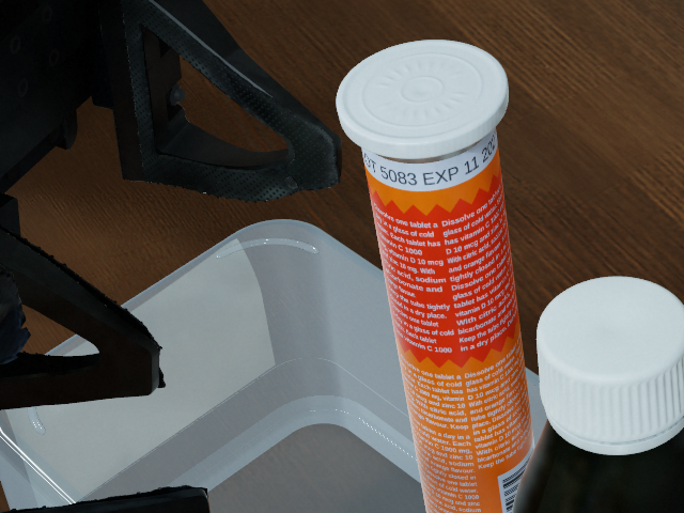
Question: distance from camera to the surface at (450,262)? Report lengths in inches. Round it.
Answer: 16 inches or so.

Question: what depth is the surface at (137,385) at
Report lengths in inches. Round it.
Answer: 18 inches from the camera.

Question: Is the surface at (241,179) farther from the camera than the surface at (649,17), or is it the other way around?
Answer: My answer is the surface at (649,17).

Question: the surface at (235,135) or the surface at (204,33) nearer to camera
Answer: The surface at (204,33) is closest.

